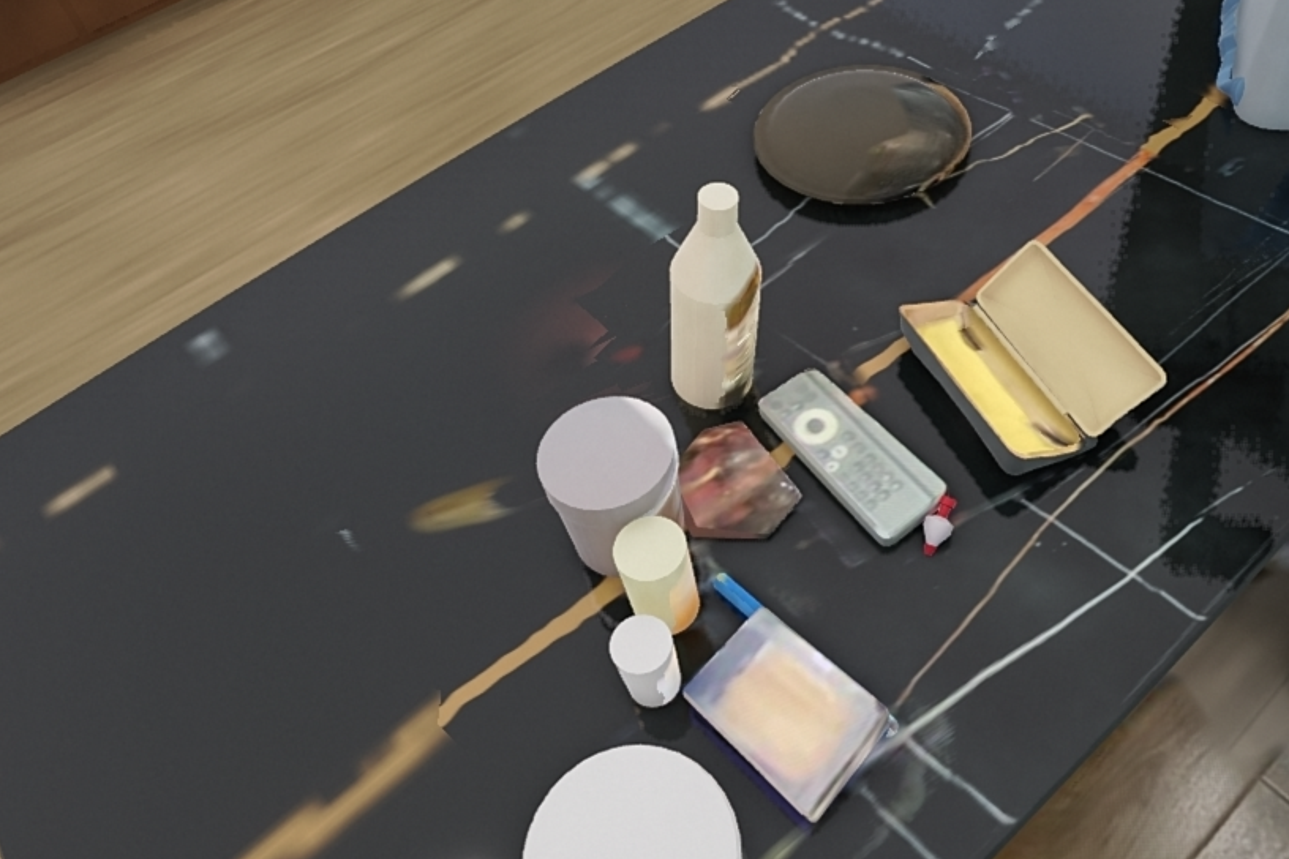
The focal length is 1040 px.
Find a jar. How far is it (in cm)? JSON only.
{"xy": [631, 444], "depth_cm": 67.5}
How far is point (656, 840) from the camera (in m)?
0.56
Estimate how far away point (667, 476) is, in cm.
66.3
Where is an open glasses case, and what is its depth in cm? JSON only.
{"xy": [1022, 400], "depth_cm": 77.5}
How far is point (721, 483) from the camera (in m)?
0.74
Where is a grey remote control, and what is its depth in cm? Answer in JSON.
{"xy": [863, 466], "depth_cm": 74.2}
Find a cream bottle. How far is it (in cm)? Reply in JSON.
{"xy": [716, 310], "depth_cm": 71.5}
